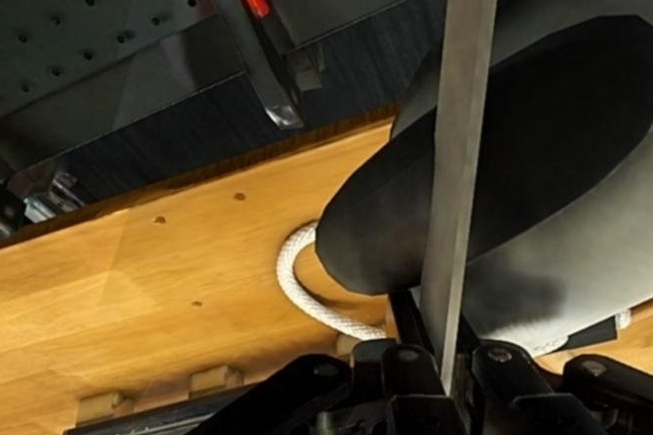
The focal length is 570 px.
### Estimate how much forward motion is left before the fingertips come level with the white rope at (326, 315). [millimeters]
roughly 395mm

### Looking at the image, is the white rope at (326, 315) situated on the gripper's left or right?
left

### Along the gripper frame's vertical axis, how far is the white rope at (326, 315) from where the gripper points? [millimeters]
182mm down

